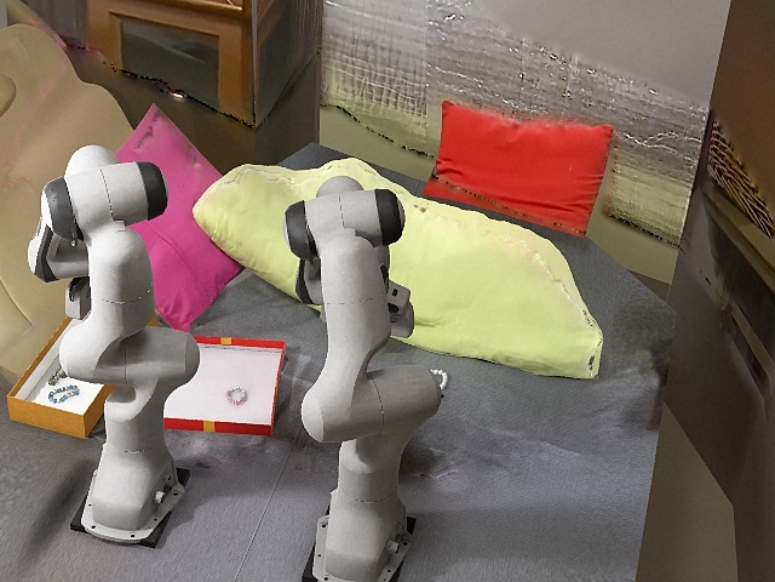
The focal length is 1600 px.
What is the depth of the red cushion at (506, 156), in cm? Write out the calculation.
Actual size: about 41.2 cm
Endpoints: (440, 139), (601, 182)
Apparent size = sqrt((601 - 440)^2 + (182 - 139)^2) = 167 px
Distance = focal length * actual size / apparent size = 1600 * 41.2 / 167 = 394.7 cm
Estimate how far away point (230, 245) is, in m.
3.565
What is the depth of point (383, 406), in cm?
279.8
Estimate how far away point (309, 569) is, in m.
2.974
